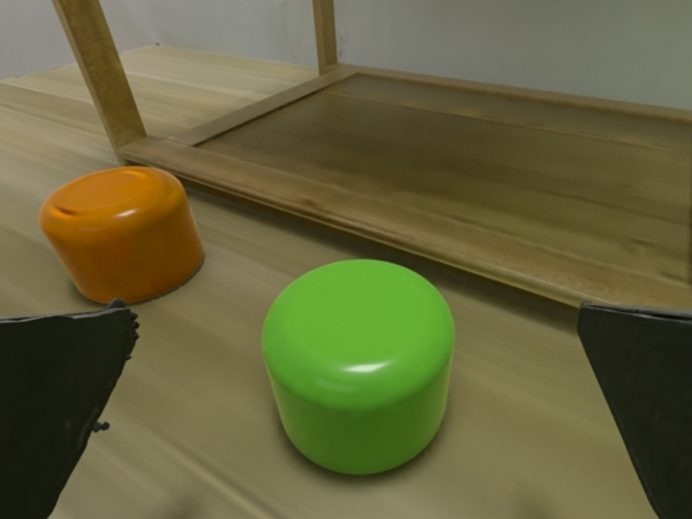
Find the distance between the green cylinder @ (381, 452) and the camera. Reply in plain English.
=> About 106 mm from the camera.
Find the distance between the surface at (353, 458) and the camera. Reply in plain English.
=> About 107 mm from the camera.
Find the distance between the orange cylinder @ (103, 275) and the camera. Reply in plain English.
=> About 167 mm from the camera.
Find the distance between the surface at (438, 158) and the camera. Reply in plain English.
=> About 230 mm from the camera.
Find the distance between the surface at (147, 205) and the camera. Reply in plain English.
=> About 163 mm from the camera.
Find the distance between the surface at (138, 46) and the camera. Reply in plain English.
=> About 596 mm from the camera.
